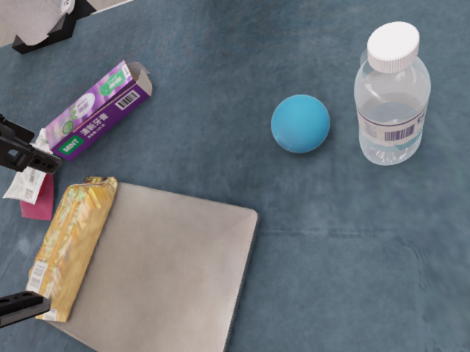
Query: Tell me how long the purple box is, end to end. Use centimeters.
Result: 20.6 centimeters
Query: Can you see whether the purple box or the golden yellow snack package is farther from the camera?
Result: the purple box
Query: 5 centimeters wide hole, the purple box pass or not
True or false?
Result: false
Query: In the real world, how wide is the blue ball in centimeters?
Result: 6.2 centimeters
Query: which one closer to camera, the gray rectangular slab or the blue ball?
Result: the blue ball
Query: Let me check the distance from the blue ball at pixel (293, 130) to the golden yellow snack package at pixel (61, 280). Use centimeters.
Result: 34.7 centimeters
